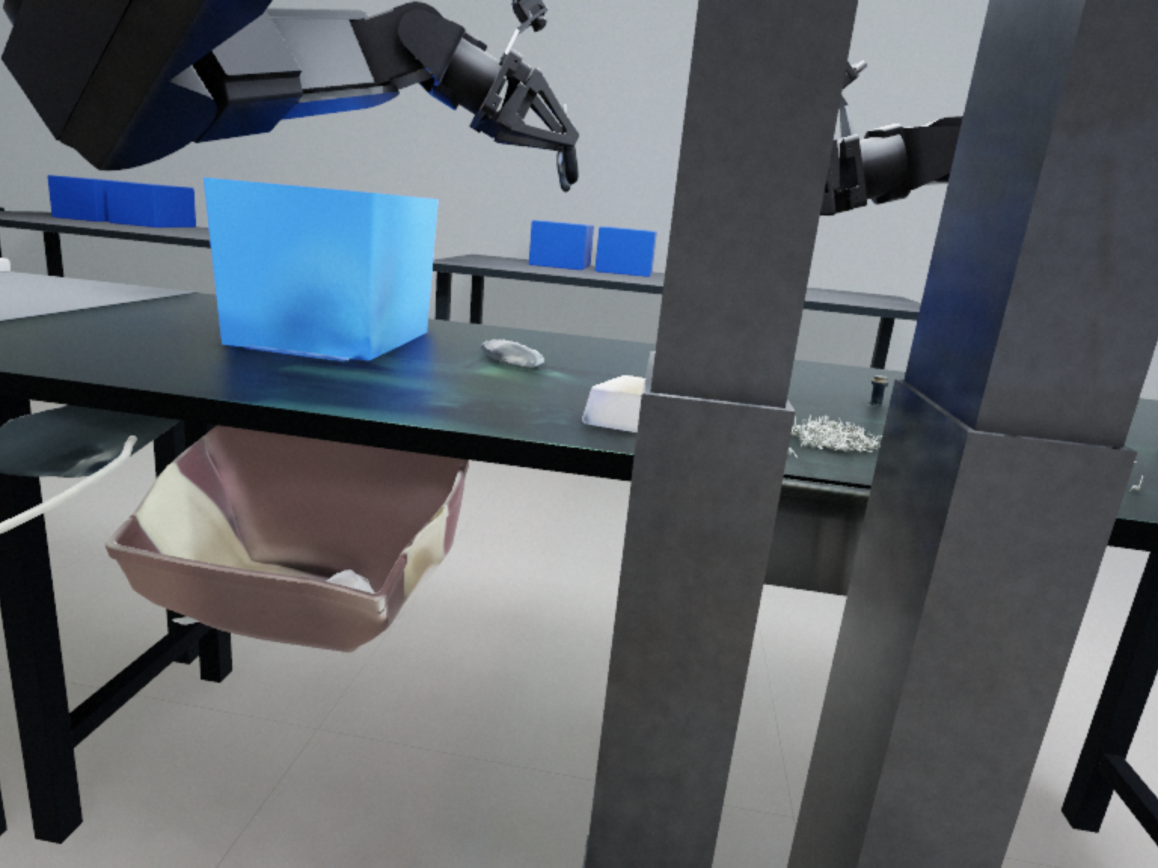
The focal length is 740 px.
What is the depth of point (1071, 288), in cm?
19.9
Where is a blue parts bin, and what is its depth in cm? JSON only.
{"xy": [330, 252], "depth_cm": 81.6}
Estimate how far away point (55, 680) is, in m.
0.96
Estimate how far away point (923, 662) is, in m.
0.23
